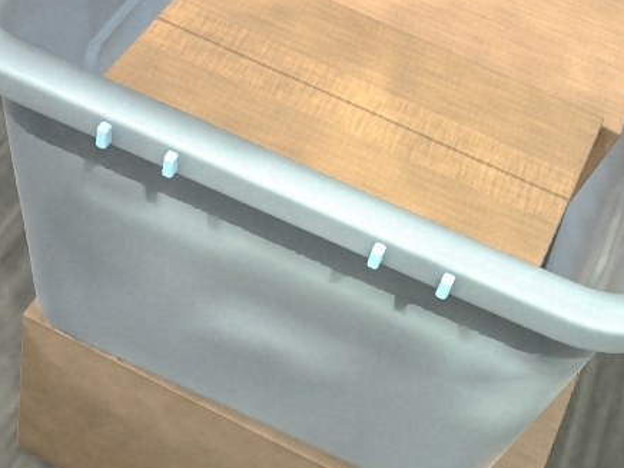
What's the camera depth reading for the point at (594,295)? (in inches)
Approx. 23.5 inches.
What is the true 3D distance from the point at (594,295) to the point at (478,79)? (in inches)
Approx. 8.9 inches.
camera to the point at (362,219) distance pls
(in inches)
Approx. 23.6 inches.
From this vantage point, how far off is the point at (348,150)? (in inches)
Approx. 27.9 inches.
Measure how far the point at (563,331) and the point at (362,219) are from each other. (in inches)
Approx. 4.6 inches.
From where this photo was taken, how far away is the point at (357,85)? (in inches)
Approx. 29.4 inches.
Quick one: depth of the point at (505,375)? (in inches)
Approx. 27.1 inches.
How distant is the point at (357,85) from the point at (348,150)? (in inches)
Approx. 2.3 inches.
